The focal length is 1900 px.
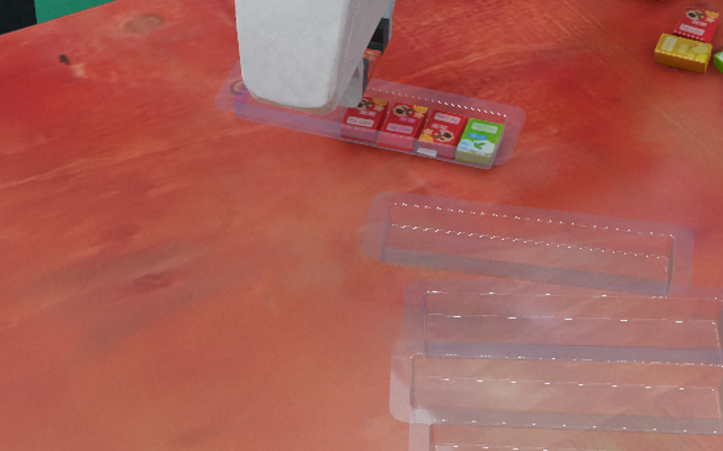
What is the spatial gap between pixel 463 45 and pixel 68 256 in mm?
232

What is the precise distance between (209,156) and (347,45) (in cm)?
14.0

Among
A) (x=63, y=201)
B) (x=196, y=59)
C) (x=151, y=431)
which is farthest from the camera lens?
(x=196, y=59)

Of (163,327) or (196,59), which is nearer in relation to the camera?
(163,327)

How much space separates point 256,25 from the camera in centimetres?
72.8

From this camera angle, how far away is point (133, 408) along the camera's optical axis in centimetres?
73.1

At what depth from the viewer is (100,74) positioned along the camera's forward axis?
894mm

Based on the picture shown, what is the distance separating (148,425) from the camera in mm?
724

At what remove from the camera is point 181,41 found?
915 mm

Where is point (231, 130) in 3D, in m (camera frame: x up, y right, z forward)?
(0.043, -0.059, 0.863)

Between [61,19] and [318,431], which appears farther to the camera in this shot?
[61,19]

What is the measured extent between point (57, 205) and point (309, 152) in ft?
0.374

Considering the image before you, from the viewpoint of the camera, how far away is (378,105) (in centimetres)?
86.5

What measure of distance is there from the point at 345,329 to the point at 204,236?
82 mm

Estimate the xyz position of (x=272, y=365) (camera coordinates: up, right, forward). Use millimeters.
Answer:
(-55, -35, 749)

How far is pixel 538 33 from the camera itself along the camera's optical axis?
3.039ft

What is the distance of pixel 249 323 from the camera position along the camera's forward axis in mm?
767
